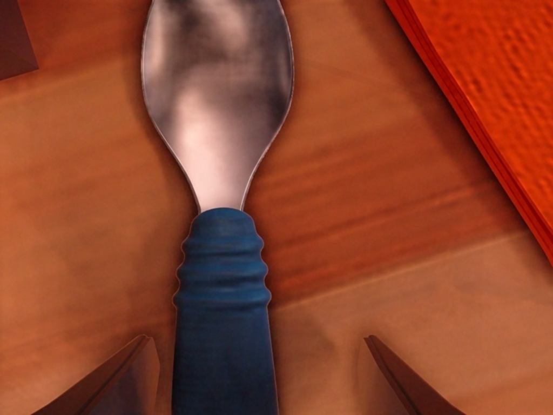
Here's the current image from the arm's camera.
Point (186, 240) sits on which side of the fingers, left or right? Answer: Pretty sure it's left.
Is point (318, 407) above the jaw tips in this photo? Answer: No.
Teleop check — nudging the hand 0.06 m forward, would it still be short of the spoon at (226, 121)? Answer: no
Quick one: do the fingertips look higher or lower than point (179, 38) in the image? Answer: In the image, the fingertips appear lower than point (179, 38).
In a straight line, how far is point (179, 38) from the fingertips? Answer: Close to 0.065 m.
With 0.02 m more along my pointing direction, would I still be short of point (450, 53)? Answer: yes
